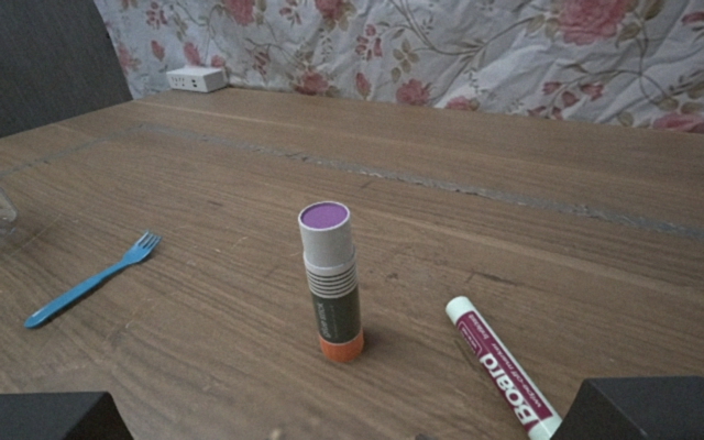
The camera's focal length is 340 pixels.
The straight-line distance between the gripper tips and the dark red marker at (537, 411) is 9.2 cm.
Considering the glue stick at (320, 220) and the blue fork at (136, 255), the one nearest the gripper tips turns out to be the glue stick.
Projected onto the approach axis, the distance from the fingertips to the spot at (454, 348) comes to 6.8 cm.
From the viewpoint of this photo, the spot at (648, 326) is 21.3 cm away.
The gap between the jaw tips and the spot at (101, 242) is about 31.3 cm.
Compared with the jaws, the spot at (454, 348) is off to the right.
To point right at the spot at (648, 326), I need to shift 19.0 cm to the right and 0.4 cm up.
